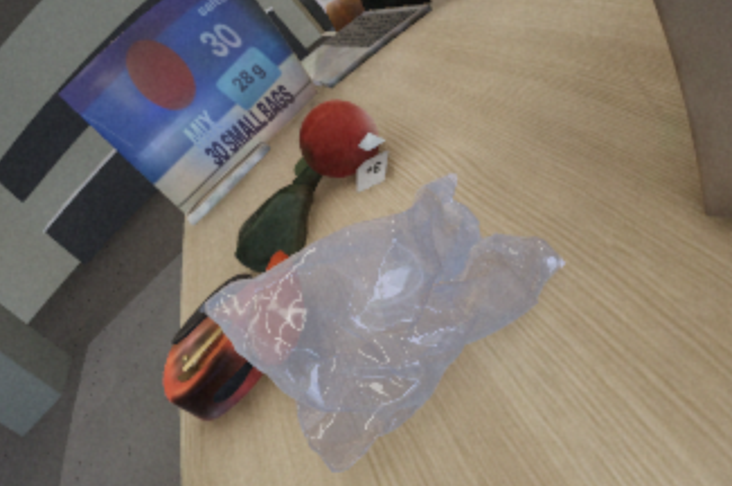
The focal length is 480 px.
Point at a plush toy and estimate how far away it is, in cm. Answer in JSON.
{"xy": [350, 147], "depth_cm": 40.6}
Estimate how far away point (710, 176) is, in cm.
15.8
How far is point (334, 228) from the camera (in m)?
0.40
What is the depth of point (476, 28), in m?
0.49
